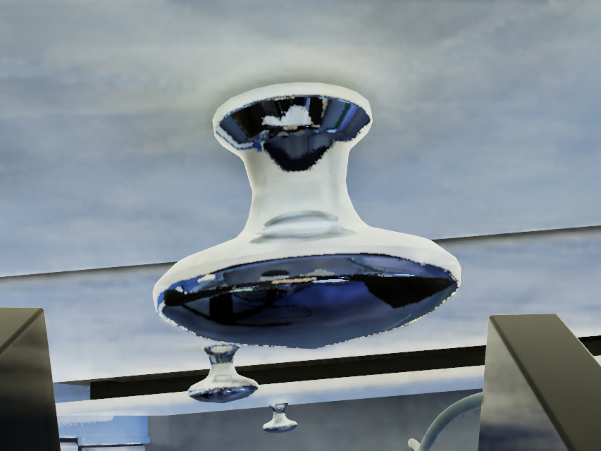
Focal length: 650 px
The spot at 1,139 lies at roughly 7.6 cm from the camera.
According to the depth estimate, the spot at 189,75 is 6.5 cm from the camera.
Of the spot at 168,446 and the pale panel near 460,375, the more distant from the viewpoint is the spot at 168,446.
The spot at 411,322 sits 6.6 cm from the camera.
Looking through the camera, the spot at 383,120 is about 7.8 cm away.
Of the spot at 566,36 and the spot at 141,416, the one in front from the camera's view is the spot at 566,36.
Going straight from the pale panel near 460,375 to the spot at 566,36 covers 39.2 cm.
